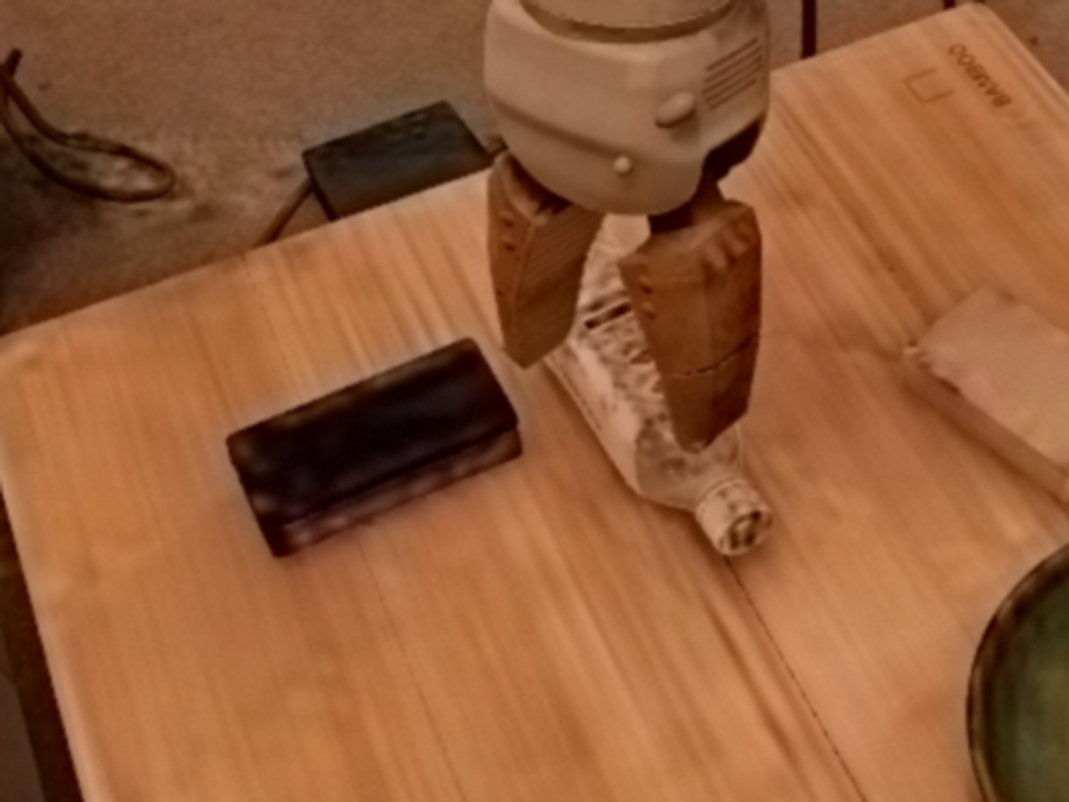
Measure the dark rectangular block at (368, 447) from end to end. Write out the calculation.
Physical size ≈ 12.8 cm
Edges: (248, 499), (503, 390)
Size in pixels = √((503 - 248)² + (499 - 390)²) = 277 px
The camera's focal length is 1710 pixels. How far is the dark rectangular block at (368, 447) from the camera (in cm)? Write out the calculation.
Depth = focal length × physical size / size in pixels = 1710 × 12.8 / 277 = 79.0 cm
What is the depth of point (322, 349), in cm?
87.3
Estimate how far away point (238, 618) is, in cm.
78.2
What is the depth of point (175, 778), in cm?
73.7
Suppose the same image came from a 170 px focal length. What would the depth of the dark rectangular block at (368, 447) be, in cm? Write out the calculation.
Depth = focal length × physical size / size in pixels = 170 × 12.8 / 277 = 7.9 cm
